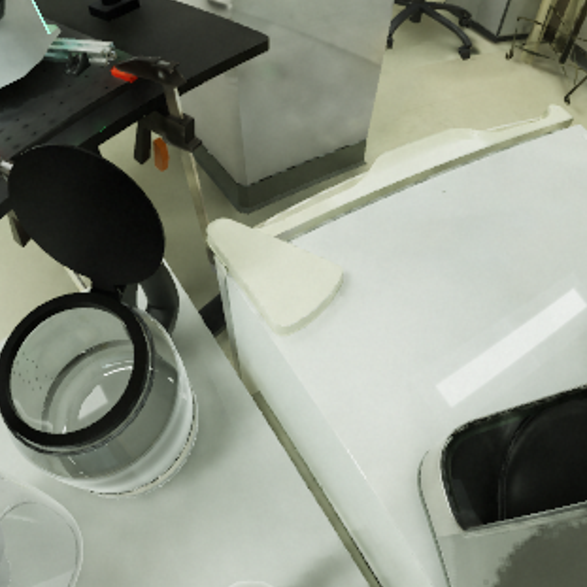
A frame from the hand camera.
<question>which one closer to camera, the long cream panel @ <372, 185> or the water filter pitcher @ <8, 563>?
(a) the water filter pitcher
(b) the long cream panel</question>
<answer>a</answer>
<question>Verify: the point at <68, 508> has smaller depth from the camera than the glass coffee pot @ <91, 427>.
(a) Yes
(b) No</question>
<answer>b</answer>
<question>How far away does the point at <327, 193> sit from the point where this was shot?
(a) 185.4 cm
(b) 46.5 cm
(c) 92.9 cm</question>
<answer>b</answer>
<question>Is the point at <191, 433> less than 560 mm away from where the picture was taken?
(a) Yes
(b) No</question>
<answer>a</answer>
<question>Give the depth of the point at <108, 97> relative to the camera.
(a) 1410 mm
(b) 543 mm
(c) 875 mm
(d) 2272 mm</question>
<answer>b</answer>
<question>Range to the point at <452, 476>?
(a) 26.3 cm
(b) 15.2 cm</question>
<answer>a</answer>
